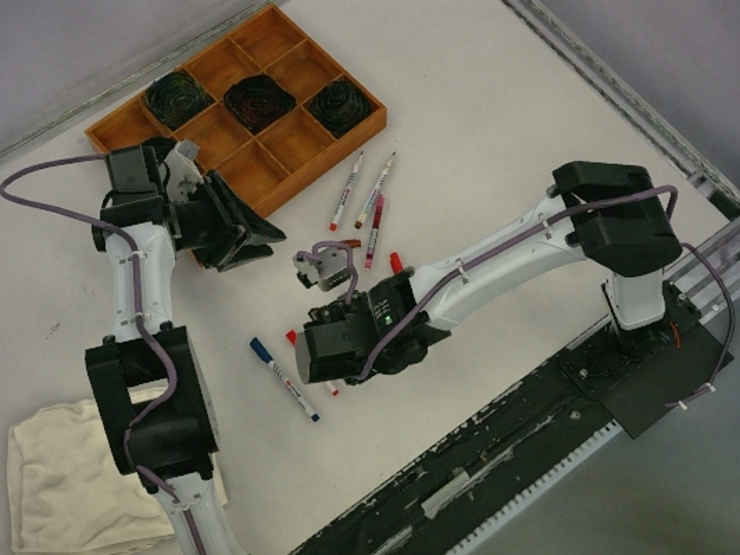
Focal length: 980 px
Question: hey which is further back, the point at (203, 498) or the white pen located at (293, 393)
Answer: the white pen located at (293, 393)

Question: Find the distance between the red pen located at (378, 208) and the camera. I need it in m.
Answer: 1.38 metres

Question: What's the camera depth reading for the point at (79, 290), in m?
Answer: 1.34 metres

Question: Is the distance from the camera to the point at (340, 132) smaller than the distance from the camera to the point at (182, 153)? Reply YES or NO.
Answer: NO

Question: From the red pen located at (378, 208), how far is the white pen located at (293, 393), in m?
Answer: 0.29 metres

Question: Compute the depth of the point at (461, 468) in camera coordinates. I need it in m.
Answer: 1.23 metres

Question: please estimate depth for the point at (25, 50)
I need it in m.
Answer: 1.34 metres

